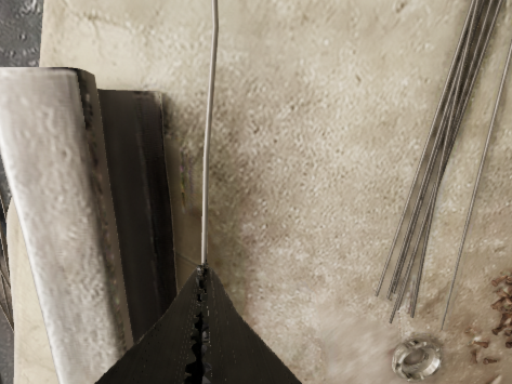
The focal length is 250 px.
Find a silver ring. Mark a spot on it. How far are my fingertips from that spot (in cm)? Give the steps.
Where the fingertips would meet: at (204, 279), depth ≈ 9.7 cm
Silver ring: at (408, 372), depth ≈ 20.5 cm
Ahead = object depth - fingertip depth = 20.5 - 9.7 = 10.8 cm
Right of the fingertips ≈ 15.4 cm
Down from the fingertips ≈ 11.1 cm
Distance = √(ahead² + right² + down²) = √(10.8² + 15.4² + 11.1²) = 21.8 cm
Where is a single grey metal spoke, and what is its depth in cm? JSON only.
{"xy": [213, 66], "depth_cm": 8.0}
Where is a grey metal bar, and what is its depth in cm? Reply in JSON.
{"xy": [106, 239], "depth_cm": 11.1}
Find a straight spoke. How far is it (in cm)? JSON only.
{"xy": [416, 290], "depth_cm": 18.4}
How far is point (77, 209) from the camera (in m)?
0.104
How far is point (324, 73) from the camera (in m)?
0.149
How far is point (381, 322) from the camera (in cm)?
19.6
